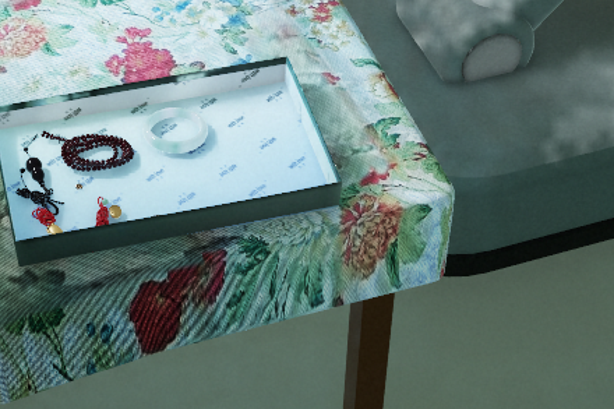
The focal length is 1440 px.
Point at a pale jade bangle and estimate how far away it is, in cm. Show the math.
Location: (191, 143)
Opposite edges: (142, 130), (207, 130)
Size in the image = 207 - 142 = 65 px
Physical size ≈ 7.2 cm
Distance from the camera = focal length * physical size / size in the image = 1440 * 7.2 / 65 = 159.5 cm
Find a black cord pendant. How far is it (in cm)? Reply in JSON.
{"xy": [30, 164], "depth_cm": 154.4}
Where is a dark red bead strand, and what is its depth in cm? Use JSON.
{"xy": [76, 161], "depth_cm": 154.7}
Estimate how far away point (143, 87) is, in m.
1.613
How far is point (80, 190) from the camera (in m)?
1.534
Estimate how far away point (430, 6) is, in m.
2.195
